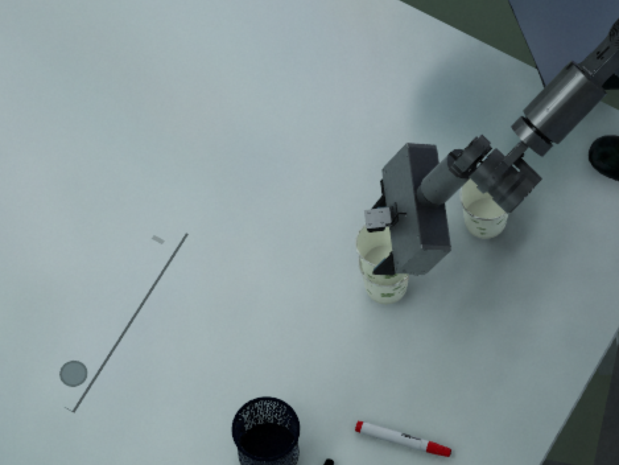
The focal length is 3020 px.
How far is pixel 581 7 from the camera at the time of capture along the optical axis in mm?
4228

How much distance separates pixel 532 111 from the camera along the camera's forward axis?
3.785 m

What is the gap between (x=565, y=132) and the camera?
12.432 feet

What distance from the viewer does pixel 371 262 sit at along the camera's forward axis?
13.573ft

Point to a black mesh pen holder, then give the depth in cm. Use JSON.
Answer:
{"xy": [275, 443], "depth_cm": 411.0}

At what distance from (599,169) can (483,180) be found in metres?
0.476

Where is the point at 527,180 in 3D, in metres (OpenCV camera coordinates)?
(0.275, -0.066, 3.812)

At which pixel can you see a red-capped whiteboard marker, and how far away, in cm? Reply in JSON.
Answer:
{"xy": [413, 444], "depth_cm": 409.0}

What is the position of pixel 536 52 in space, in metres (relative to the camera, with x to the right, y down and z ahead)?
(0.316, -0.251, 4.211)

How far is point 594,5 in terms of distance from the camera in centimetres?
422.6

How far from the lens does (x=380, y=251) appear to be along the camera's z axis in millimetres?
4143

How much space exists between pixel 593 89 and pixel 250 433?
0.719 m

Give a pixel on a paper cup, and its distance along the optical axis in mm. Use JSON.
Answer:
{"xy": [386, 292], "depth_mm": 4135}

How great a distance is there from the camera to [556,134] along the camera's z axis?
3.782 meters

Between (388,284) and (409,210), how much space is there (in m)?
0.214

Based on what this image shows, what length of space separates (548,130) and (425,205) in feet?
0.744

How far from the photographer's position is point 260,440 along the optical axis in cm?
411.2
